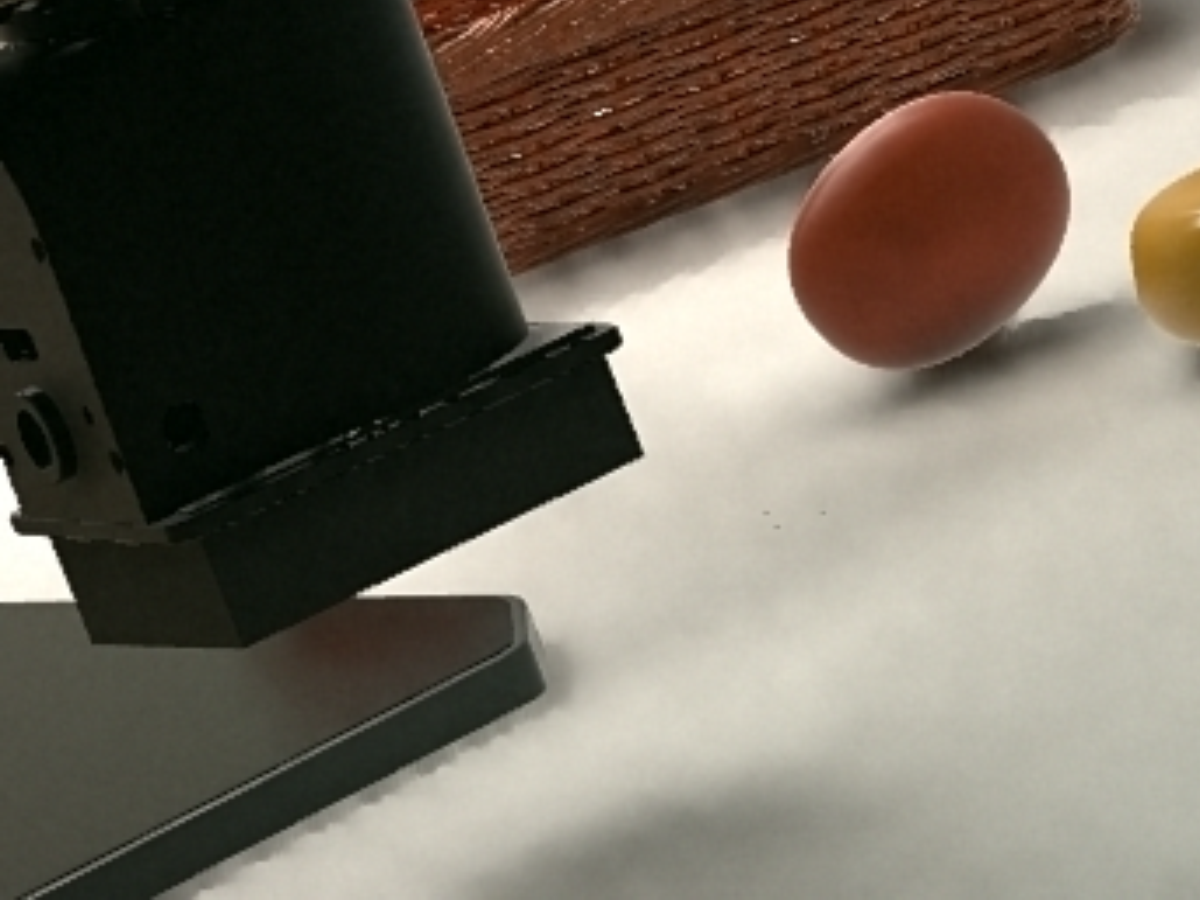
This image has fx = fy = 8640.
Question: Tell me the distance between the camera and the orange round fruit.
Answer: 6.0 ft.

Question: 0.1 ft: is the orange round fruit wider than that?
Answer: Yes.

